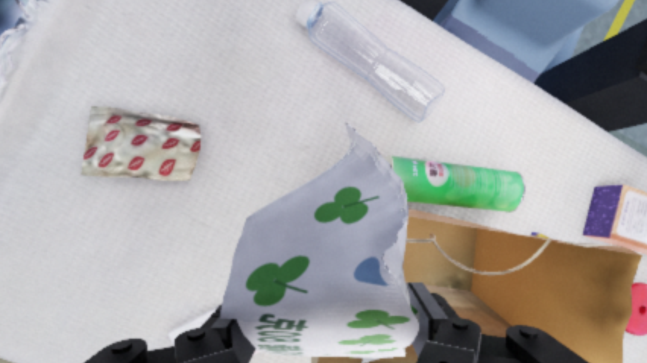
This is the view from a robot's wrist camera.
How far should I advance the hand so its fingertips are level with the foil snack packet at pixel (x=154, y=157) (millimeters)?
About 339 mm.
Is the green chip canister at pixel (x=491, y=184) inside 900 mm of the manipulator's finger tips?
Yes
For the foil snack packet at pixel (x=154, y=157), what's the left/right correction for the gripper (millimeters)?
Looks like 239 mm to the left.
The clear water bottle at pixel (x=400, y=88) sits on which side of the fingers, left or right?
Should be right.
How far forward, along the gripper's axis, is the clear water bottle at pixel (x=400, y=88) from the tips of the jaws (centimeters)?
The clear water bottle at pixel (x=400, y=88) is 37 cm ahead.
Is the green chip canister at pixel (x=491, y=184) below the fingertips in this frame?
No.
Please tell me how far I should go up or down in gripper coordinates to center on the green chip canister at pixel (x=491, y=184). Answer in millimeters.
The gripper's vertical error to the green chip canister at pixel (x=491, y=184), expressed in its own frame, is 23 mm up.
